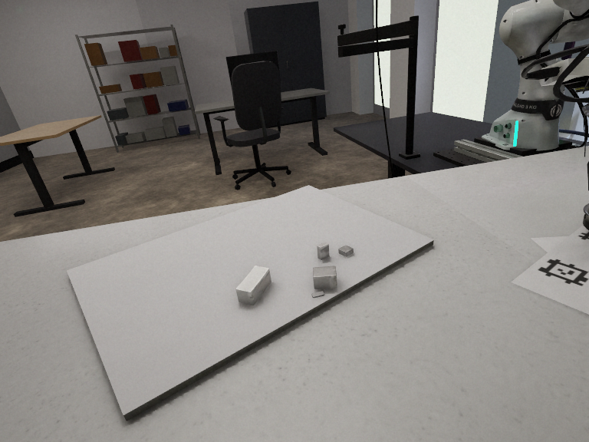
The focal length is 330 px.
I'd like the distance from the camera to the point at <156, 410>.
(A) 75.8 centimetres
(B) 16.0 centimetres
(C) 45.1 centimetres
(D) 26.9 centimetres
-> D
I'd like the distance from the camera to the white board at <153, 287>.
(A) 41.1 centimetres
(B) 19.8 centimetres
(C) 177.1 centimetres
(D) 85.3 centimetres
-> A
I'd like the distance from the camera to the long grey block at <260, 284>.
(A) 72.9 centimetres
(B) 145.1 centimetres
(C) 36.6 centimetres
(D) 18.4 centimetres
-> C
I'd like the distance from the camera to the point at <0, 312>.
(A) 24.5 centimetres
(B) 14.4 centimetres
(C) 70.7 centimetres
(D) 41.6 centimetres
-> D
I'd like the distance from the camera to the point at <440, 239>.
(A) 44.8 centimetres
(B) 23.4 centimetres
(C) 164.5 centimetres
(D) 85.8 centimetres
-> A
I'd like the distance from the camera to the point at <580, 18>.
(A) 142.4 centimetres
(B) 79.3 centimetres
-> B
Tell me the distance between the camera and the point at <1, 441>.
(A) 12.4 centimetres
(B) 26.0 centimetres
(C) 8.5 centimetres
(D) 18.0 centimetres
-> B
